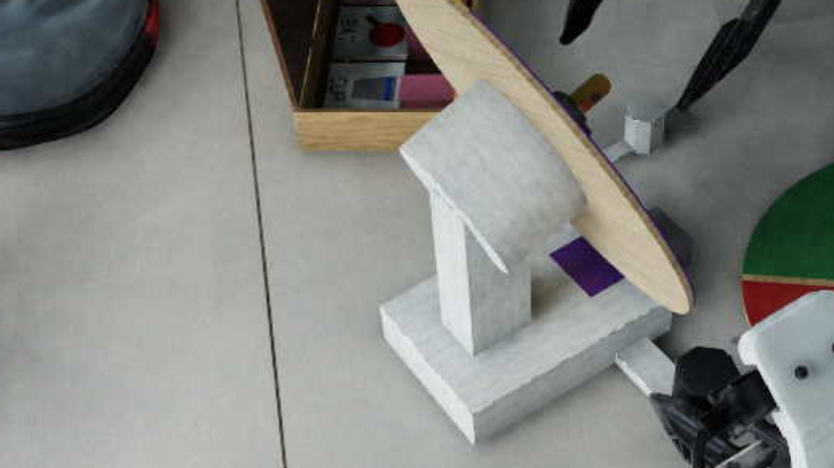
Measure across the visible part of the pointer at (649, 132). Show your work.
Actual span ~ 3.3 cm
Opposite edges: (631, 101), (659, 149)
Span in the image = sqrt((659 - 631)**2 + (149 - 101)**2) = 56 px
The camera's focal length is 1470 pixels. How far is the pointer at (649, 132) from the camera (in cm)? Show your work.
Depth = focal length * actual span / span in the image = 1470 * 3.3 / 56 = 86.6 cm
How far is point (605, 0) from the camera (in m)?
0.937
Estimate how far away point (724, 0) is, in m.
0.923
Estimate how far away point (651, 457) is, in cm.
72.3
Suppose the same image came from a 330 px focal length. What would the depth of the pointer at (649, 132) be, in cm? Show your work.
Depth = focal length * actual span / span in the image = 330 * 3.3 / 56 = 19.4 cm
